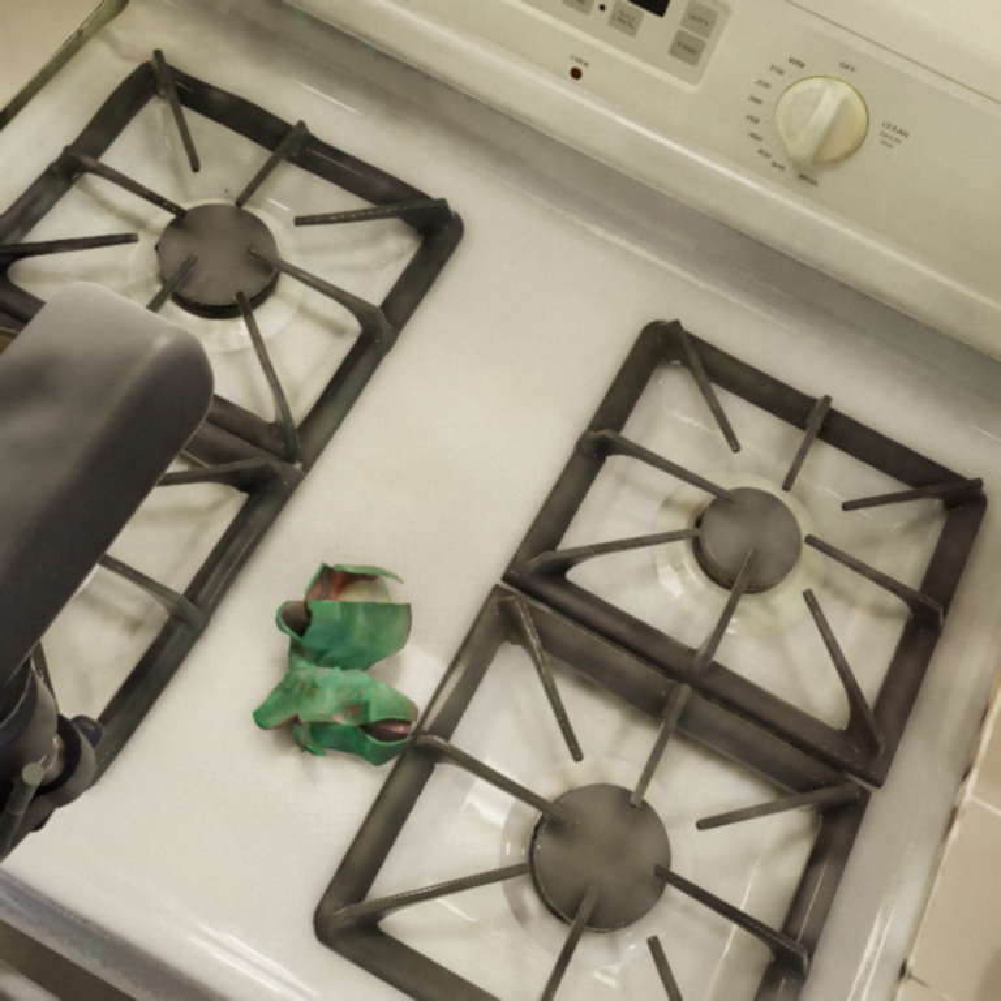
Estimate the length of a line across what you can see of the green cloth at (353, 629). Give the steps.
True span: about 10.5 cm
Endpoints: (328, 749), (367, 565)
Span in the image = sqrt((367 - 328)^2 + (749 - 565)^2) = 188 px
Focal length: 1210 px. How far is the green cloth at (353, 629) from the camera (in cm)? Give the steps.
Depth = focal length * true span / span in the image = 1210 * 10.5 / 188 = 67.6 cm
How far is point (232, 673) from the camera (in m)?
0.701
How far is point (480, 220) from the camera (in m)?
0.857
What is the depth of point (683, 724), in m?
0.723
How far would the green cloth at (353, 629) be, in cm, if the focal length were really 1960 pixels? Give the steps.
Depth = focal length * true span / span in the image = 1960 * 10.5 / 188 = 109.5 cm
